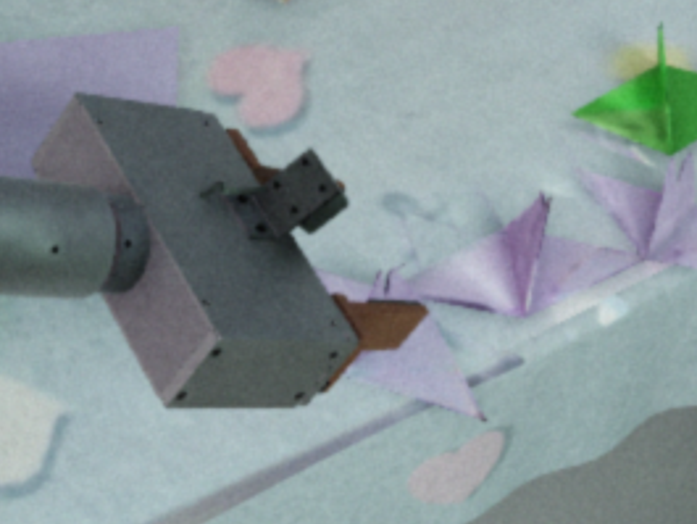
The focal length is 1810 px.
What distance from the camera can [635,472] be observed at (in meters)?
1.487

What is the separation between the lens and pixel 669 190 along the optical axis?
0.990 m

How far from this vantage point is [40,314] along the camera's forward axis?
3.364 ft

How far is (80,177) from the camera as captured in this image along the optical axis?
0.779 m

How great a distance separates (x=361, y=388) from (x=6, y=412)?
19.7cm

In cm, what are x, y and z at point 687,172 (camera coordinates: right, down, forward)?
(18.2, -4.8, 99.1)

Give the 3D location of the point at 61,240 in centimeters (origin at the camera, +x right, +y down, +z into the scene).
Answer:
(-11.3, -0.8, 70.7)

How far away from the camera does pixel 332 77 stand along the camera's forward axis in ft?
3.620

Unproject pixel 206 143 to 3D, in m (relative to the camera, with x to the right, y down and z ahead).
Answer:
(-0.064, -0.054, 0.819)

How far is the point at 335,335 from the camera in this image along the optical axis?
30.14 inches

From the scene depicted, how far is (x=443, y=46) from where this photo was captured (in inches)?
43.73

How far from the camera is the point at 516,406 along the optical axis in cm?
102.8

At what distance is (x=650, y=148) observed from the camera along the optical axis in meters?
1.059
